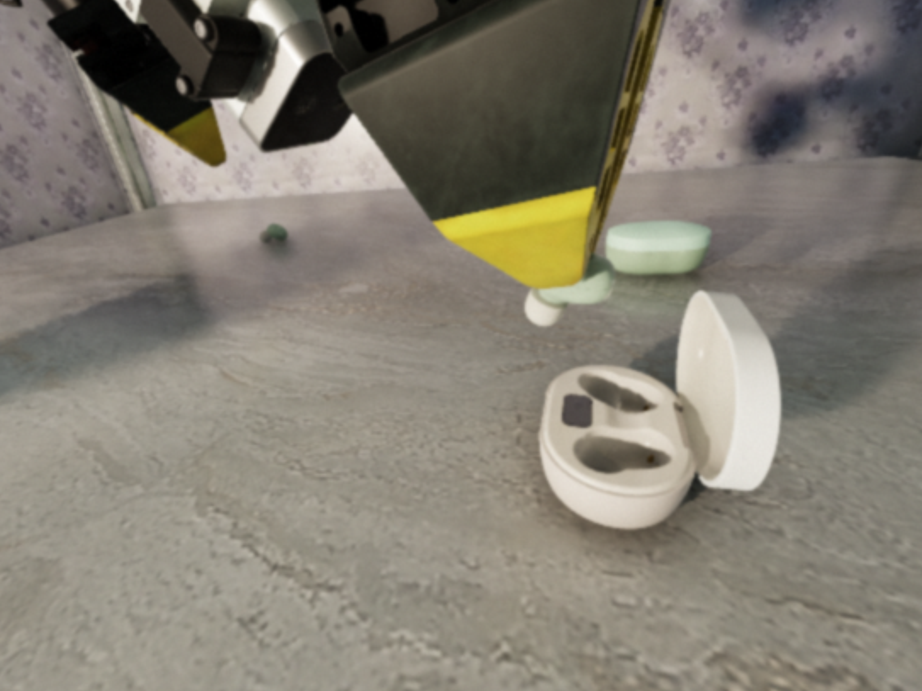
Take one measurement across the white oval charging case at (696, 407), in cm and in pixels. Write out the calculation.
Real size: about 5.9 cm
Opposite edges: (555, 493), (775, 360)
Size in pixels = sqrt((775 - 555)^2 + (493 - 360)^2) = 257 px
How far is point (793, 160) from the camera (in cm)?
58.1
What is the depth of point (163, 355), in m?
0.227
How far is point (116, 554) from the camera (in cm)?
12.0
